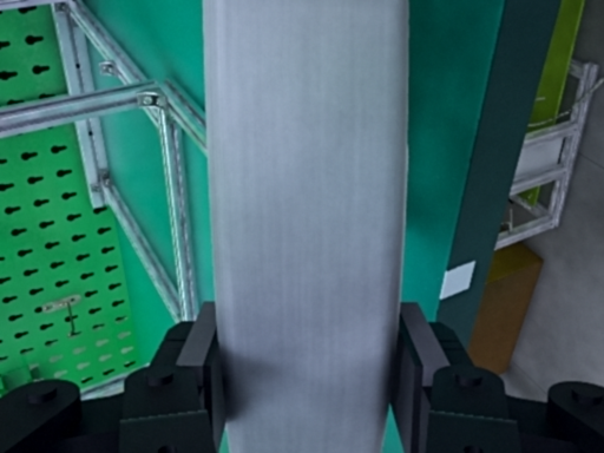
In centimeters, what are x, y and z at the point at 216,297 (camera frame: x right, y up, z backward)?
(-1.6, -1.4, -12.7)

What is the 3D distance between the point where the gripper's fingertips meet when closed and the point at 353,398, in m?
0.022

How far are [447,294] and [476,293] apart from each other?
0.026 metres

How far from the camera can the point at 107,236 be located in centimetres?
132.5

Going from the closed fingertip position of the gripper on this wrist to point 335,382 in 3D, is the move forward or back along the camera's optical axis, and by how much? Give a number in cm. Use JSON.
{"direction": "back", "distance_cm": 2.2}

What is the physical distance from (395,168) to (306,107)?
0.019 meters

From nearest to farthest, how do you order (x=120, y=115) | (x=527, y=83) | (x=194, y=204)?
(x=527, y=83) → (x=194, y=204) → (x=120, y=115)

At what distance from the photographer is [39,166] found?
3.841 ft

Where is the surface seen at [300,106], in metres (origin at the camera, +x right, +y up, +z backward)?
(0.000, 0.020, -0.113)

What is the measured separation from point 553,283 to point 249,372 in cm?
144.0

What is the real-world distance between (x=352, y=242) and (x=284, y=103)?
0.027 metres

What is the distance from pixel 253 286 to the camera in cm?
12.2

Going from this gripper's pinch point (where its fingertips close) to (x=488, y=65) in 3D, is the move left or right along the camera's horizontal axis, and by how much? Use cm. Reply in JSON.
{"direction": "right", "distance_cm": 8.1}

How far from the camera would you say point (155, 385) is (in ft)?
0.367

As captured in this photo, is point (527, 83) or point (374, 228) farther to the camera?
point (527, 83)

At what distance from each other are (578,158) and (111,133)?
87.8 cm

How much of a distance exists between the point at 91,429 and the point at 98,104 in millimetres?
605

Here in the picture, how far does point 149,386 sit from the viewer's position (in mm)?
112

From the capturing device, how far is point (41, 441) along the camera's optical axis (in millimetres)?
100

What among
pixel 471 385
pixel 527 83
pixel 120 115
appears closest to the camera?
pixel 471 385

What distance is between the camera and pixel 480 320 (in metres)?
1.462

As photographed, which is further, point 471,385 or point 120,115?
point 120,115

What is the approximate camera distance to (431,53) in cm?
32.6

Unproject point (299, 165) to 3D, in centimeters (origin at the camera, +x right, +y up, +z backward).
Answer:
(-0.1, 1.0, -11.5)

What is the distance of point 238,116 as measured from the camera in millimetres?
113

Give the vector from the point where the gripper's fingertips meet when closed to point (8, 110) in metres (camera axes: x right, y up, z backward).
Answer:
(-0.284, 0.141, -0.486)

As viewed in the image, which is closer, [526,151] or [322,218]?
[322,218]
